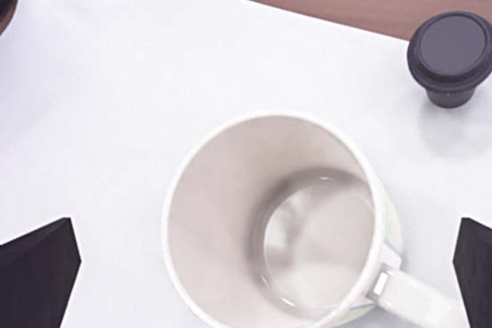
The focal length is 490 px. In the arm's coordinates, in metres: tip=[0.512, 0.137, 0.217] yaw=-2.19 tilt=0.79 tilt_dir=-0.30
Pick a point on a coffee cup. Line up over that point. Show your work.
Coffee cup: at (254, 240)
Spot straight below the gripper: (368, 291)
Gap right in the picture ~ -0.055 m
Gap up in the picture ~ 0.026 m
Picture right, in the arm's axes = (cos(yaw), sin(yaw)) = (cos(-2.19), sin(-2.19)) = (-0.580, -0.814)
Picture up, in the arm's axes = (-sin(yaw), cos(yaw)) = (0.814, -0.580)
Move = gap right * picture right + gap up * picture up = -0.055 * (-0.580, -0.814) + 0.026 * (0.814, -0.580) = (0.053, 0.030) m
Target = tip + move = (0.512, 0.137) + (0.053, 0.030) = (0.565, 0.167) m
Distance to move = sqrt(0.053**2 + 0.030**2) = 0.061 m
Already lined up (within 0.02 m)? 0.061 >= 0.02, so no
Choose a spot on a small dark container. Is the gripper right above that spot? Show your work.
Small dark container: at (447, 99)
Spot straight below the gripper: (368, 291)
Gap right in the picture ~ 0.041 m
Gap up in the picture ~ 0.086 m
Picture right, in the arm's axes = (cos(yaw), sin(yaw)) = (cos(-2.19), sin(-2.19)) = (-0.580, -0.814)
Picture up, in the arm's axes = (-sin(yaw), cos(yaw)) = (0.814, -0.580)
Move = gap right * picture right + gap up * picture up = 0.041 * (-0.580, -0.814) + 0.086 * (0.814, -0.580) = (0.046, -0.083) m
Target = tip + move = (0.512, 0.137) + (0.046, -0.083) = (0.558, 0.054) m
Distance to move = sqrt(0.046**2 + (-0.083)**2) = 0.095 m
Lined up (within 0.02 m)? 0.095 >= 0.02, so no
